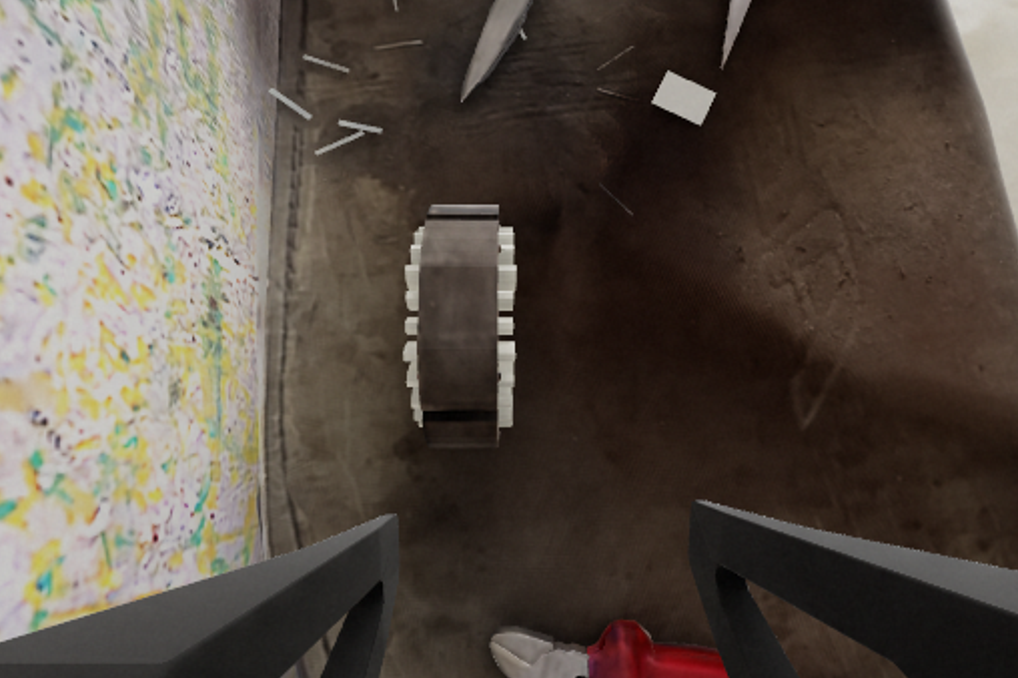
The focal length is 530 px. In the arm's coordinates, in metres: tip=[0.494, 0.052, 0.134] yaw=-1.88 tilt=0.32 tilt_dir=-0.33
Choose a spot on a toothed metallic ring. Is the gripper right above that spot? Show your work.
Toothed metallic ring: at (453, 400)
Spot straight below the gripper: (520, 458)
Error right in the image ≈ -0.026 m
Error up in the image ≈ 0.028 m
Image right, in the arm's axes = (cos(yaw), sin(yaw)) = (cos(-1.88), sin(-1.88)) = (-0.304, -0.953)
Image up, in the arm's axes = (-sin(yaw), cos(yaw)) = (0.953, -0.304)
Move = error right × image right + error up × image up = -0.026 × (-0.304, -0.953) + 0.028 × (0.953, -0.304) = (0.035, 0.016) m
Target = tip + move = (0.494, 0.052) + (0.035, 0.016) = (0.529, 0.068) m
Length of the move = √(0.035² + 0.016²) = 0.038 m
Lined up (within 0.02 m)? 0.038 ≥ 0.02, so no
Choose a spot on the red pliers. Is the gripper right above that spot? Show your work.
Red pliers: at (634, 654)
Spot straight below the gripper: (520, 458)
Error right in the image ≈ 0.049 m
Error up in the image ≈ -0.080 m
Image right, in the arm's axes = (cos(yaw), sin(yaw)) = (cos(-1.88), sin(-1.88)) = (-0.304, -0.953)
Image up, in the arm's axes = (-sin(yaw), cos(yaw)) = (0.953, -0.304)
Move = error right × image right + error up × image up = 0.049 × (-0.304, -0.953) + (-0.080) × (0.953, -0.304) = (-0.091, -0.022) m
Target = tip + move = (0.494, 0.052) + (-0.091, -0.022) = (0.403, 0.030) m
Length of the move = √((-0.091)² + (-0.022)²) = 0.094 m
Lined up (within 0.02 m)? 0.094 ≥ 0.02, so no
